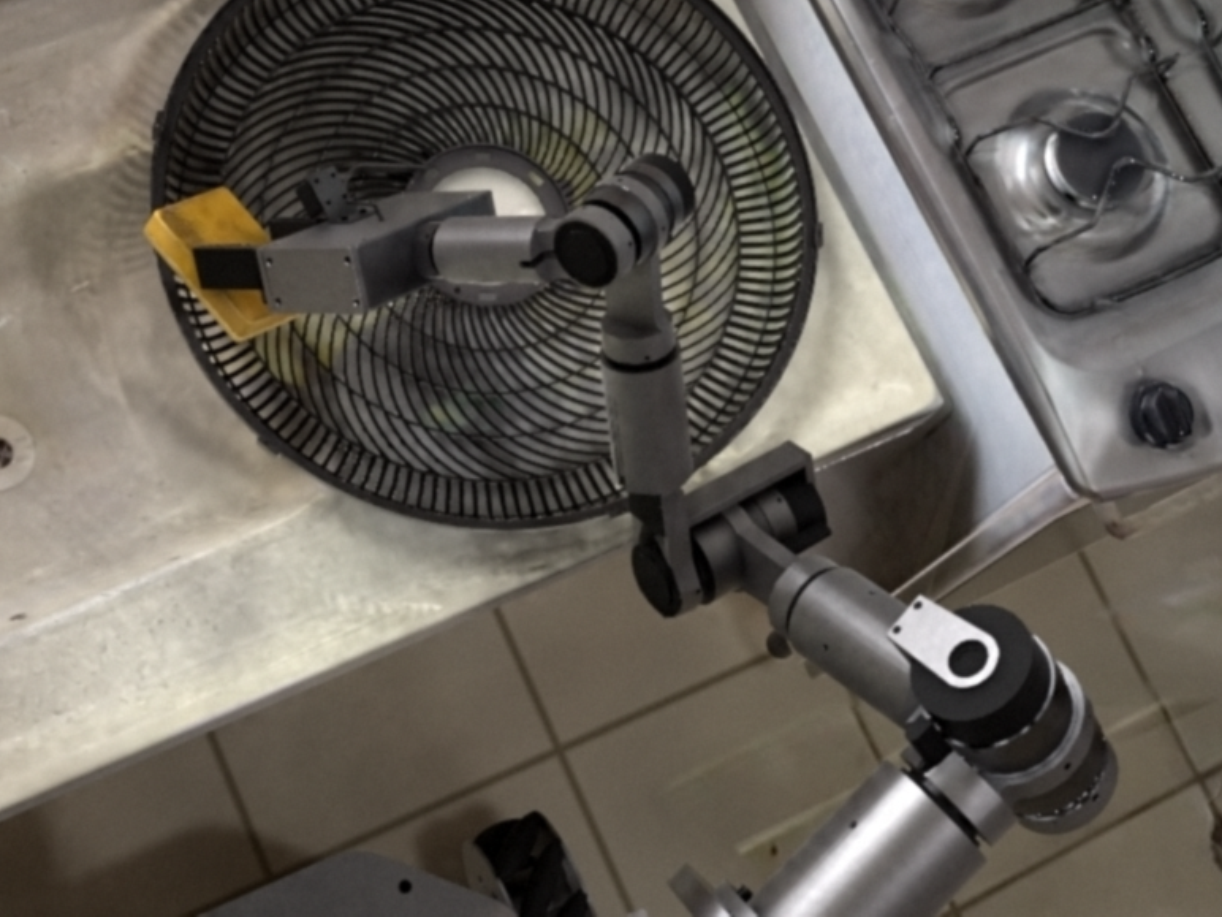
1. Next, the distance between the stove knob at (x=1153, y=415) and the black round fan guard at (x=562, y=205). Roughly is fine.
0.5m
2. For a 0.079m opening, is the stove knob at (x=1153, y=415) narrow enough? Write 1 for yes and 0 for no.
1
